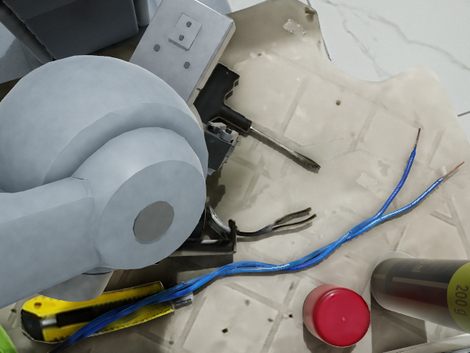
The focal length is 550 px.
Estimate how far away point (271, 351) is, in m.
0.539
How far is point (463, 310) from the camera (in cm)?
36.4
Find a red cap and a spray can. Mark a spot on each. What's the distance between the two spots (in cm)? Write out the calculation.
Red cap: at (336, 316), depth ~ 50.7 cm
Spray can: at (432, 283), depth ~ 41.3 cm
Offset across the image ~ 7.3 cm
Depth offset = 50.7 - 41.3 = 9.4 cm
Total distance = sqrt(offset across the image**2 + depth offset**2) = sqrt(7.3**2 + 9.4**2) = 11.9 cm
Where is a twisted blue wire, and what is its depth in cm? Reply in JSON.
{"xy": [410, 162], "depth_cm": 56.3}
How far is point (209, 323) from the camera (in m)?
0.539
